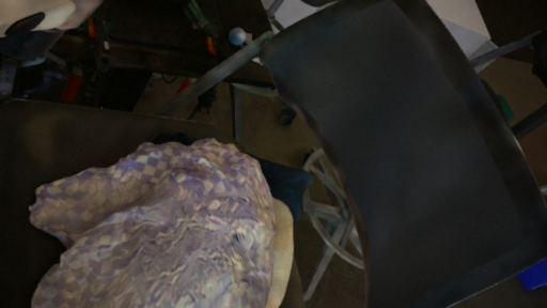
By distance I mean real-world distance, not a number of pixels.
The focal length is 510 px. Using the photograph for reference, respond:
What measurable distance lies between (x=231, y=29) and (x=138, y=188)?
0.479 metres

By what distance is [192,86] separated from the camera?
91.6 centimetres

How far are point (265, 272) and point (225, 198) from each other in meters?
0.129

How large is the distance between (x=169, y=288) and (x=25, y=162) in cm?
28.7

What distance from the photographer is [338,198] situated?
192.9cm

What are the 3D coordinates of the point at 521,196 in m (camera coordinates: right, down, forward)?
(0.299, 0.051, 0.618)

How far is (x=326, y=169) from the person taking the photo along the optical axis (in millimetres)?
2033

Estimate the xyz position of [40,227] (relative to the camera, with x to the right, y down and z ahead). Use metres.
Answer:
(-0.316, 0.099, 0.695)

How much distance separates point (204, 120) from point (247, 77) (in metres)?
1.007

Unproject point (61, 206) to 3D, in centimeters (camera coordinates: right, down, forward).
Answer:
(-29.9, 7.5, 72.4)

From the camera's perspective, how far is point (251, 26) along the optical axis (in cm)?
114.6

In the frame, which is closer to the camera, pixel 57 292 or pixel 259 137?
pixel 57 292

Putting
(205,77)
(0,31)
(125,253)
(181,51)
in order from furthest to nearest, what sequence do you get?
1. (181,51)
2. (205,77)
3. (125,253)
4. (0,31)

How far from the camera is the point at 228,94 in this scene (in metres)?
2.174

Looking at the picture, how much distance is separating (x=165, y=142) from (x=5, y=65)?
15.09 inches

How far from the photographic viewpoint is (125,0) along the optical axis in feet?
3.124

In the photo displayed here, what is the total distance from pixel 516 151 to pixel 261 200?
1.184ft

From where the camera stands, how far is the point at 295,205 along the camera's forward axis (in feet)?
3.257

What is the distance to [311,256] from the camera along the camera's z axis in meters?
1.924

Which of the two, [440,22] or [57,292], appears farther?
[440,22]

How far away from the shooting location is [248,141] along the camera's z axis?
2083mm

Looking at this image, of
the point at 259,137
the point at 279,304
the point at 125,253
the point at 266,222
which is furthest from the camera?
the point at 259,137

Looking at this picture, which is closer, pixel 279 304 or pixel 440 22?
pixel 440 22
